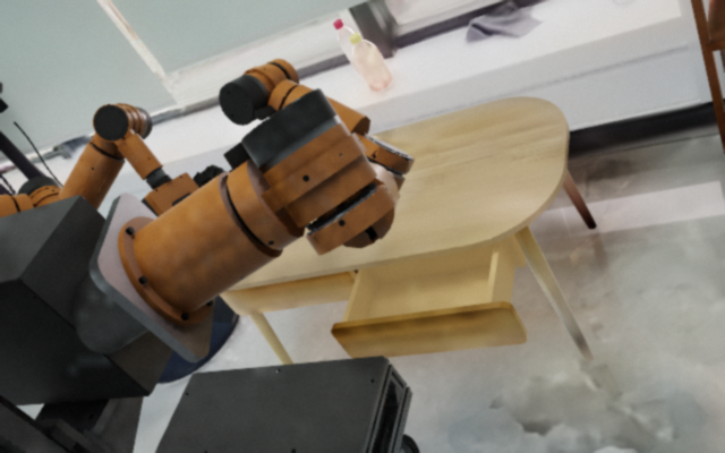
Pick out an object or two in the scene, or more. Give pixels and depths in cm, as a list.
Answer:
- grey cloth (525, 16): 216.3 cm
- peach bottle (364, 57): 220.0 cm

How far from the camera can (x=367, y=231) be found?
1013 millimetres

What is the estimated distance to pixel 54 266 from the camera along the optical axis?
0.940 meters

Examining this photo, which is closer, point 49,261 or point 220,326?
point 49,261

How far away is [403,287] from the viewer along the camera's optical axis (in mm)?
1633

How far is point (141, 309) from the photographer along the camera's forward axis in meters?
0.879

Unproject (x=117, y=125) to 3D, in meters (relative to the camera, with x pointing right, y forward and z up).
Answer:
(-0.500, 1.447, 0.207)

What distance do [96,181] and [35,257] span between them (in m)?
0.609

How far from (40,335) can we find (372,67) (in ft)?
4.831

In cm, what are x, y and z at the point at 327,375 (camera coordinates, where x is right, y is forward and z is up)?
(-7.2, 148.3, -31.1)

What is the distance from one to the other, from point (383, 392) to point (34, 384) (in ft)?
2.095

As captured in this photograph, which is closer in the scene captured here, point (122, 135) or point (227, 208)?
point (227, 208)

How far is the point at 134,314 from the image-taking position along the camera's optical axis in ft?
2.893

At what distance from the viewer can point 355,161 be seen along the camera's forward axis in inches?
34.25

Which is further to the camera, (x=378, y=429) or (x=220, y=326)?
(x=220, y=326)

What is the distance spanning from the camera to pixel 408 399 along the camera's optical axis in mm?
1497

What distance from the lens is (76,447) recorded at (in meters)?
1.045

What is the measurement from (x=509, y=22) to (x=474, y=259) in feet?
3.147
